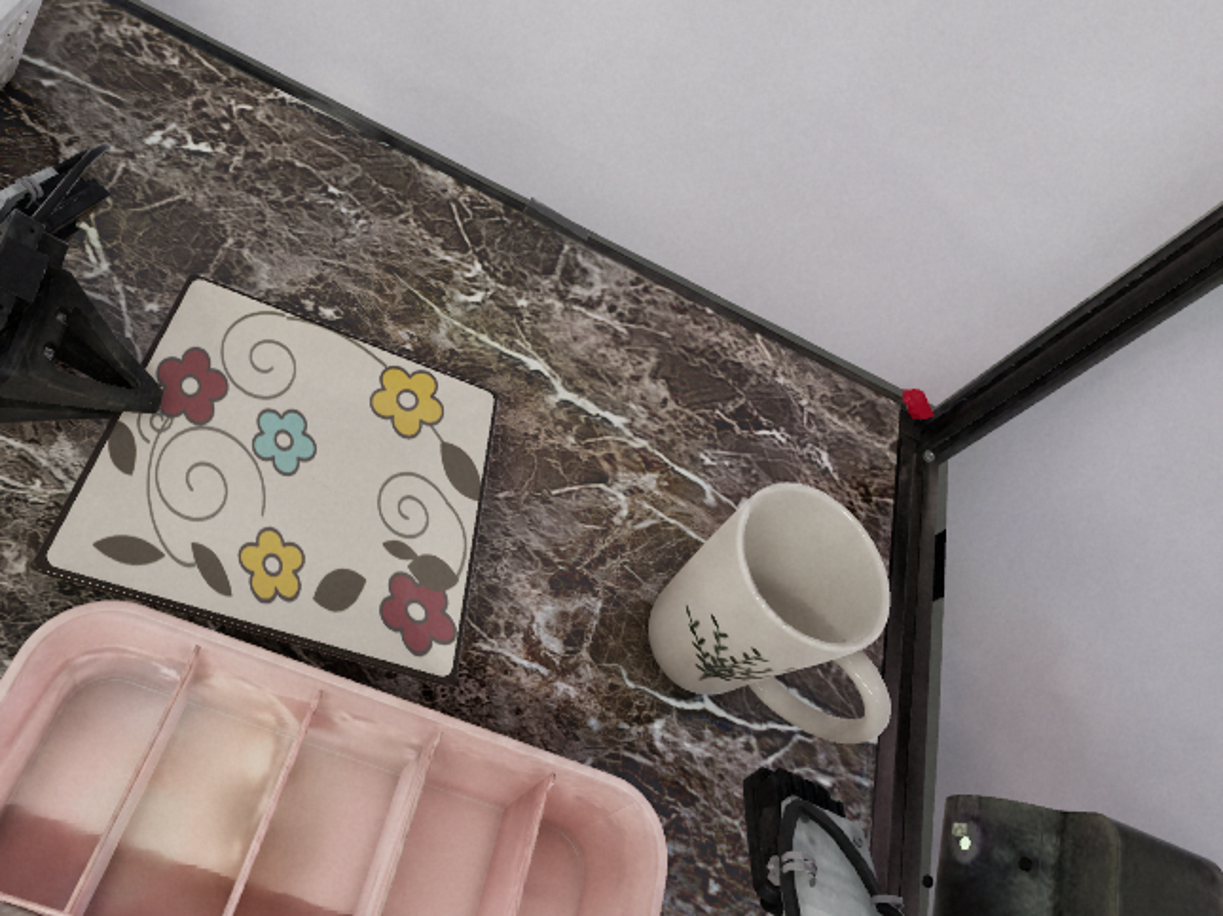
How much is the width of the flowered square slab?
roughly 204 millimeters

